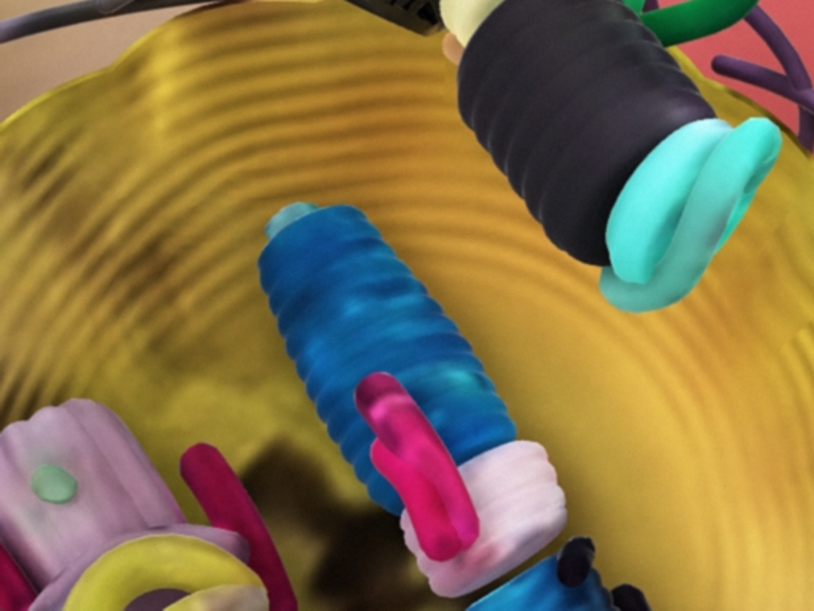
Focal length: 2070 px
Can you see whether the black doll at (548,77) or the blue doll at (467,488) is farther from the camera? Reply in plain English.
Farther: the blue doll

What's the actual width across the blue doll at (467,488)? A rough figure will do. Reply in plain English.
Roughly 0.03 m.

